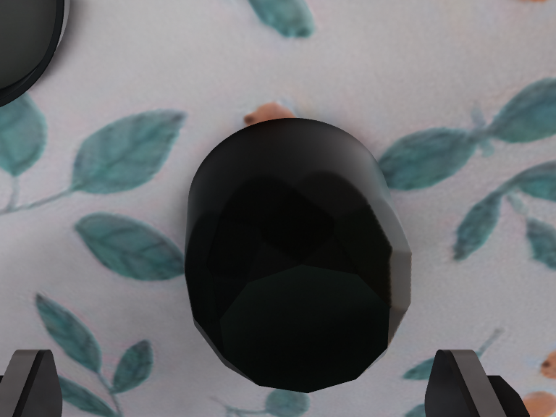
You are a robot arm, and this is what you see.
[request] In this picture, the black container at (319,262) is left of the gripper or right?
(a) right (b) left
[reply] a
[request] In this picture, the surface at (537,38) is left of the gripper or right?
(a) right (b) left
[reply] a
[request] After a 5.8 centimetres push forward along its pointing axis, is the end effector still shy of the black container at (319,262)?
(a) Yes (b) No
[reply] b
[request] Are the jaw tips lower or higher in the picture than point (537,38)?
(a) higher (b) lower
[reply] b
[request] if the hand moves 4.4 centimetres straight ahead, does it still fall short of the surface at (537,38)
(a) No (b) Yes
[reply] b
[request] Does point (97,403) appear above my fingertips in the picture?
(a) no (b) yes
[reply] a
